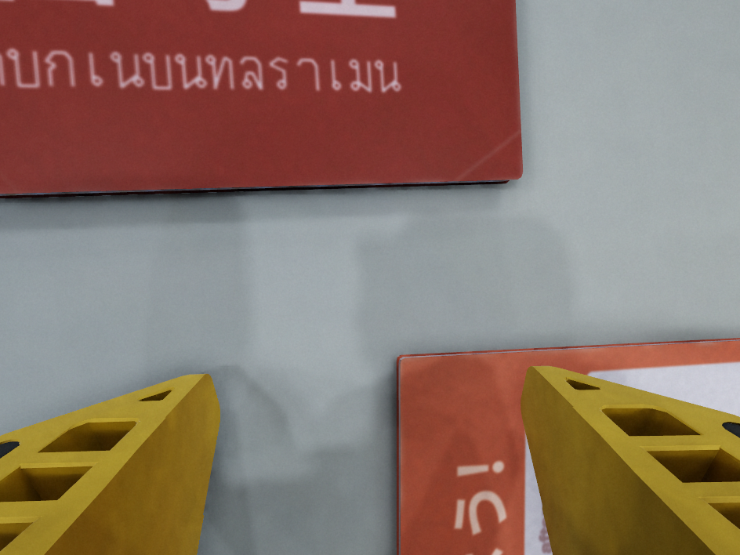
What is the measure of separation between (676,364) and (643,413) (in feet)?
0.231

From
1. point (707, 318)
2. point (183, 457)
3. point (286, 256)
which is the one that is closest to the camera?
point (183, 457)

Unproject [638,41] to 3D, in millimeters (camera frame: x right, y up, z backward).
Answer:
(80, 70, -127)

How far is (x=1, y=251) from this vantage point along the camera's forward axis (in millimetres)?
94

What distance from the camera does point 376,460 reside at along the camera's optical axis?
11.5cm

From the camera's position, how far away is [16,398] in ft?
0.316

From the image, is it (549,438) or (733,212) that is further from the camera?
(733,212)

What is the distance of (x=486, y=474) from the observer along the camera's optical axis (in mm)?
117

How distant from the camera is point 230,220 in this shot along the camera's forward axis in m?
0.104

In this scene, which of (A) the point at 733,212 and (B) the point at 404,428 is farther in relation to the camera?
(A) the point at 733,212

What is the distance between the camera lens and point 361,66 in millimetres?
103

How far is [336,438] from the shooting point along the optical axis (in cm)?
11.2

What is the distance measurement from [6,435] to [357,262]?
7.6cm

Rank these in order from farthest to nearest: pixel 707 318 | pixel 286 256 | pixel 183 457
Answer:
pixel 707 318
pixel 286 256
pixel 183 457

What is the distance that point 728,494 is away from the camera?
0.051 metres

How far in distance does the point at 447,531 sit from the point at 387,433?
0.031 meters

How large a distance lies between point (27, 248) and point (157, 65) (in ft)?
0.166

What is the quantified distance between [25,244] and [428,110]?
9.9 centimetres

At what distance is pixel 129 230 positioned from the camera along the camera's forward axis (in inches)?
3.93

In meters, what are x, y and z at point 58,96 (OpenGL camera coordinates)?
(-0.066, 0.039, -0.089)

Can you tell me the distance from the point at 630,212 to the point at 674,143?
0.086 feet

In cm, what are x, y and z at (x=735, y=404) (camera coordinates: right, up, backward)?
(11.4, -3.9, -13.4)

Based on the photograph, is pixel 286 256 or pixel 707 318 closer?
pixel 286 256
